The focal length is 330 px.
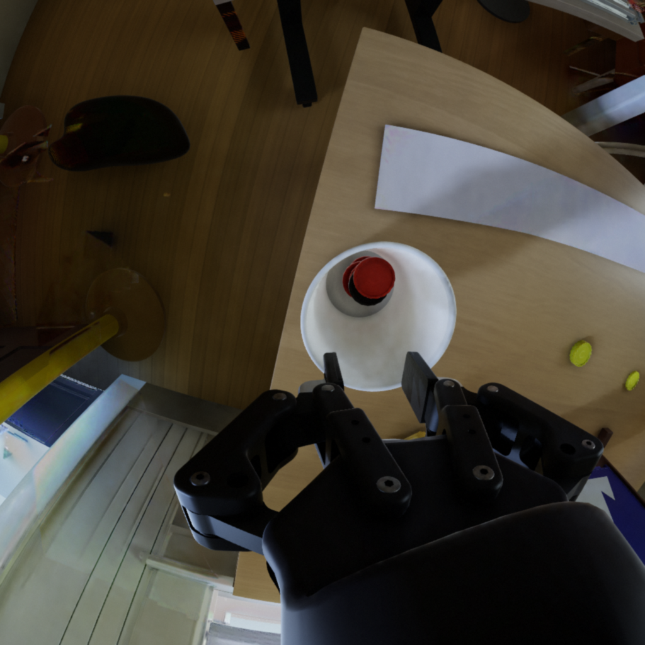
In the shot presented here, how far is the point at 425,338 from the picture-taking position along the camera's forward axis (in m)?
0.210

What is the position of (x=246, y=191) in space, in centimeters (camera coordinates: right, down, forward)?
(-23.4, -40.4, 93.9)

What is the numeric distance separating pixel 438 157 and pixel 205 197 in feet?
2.858

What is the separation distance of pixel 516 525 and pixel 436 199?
277 mm

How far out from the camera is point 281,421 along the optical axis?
0.114 metres

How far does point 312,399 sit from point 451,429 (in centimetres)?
5.6

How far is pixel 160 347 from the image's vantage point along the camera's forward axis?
110.1 cm

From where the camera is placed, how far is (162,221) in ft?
3.139

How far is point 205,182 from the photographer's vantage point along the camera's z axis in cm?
92.4

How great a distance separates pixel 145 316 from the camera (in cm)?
100.4

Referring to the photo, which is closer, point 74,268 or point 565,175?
point 565,175

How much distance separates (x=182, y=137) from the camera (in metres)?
0.764

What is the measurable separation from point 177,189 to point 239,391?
2.424 ft

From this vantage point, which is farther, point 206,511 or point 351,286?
point 351,286

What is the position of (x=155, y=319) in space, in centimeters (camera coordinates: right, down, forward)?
(-56.9, -1.2, 101.7)

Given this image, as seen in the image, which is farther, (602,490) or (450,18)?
(450,18)

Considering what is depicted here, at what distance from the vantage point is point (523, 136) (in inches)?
9.52
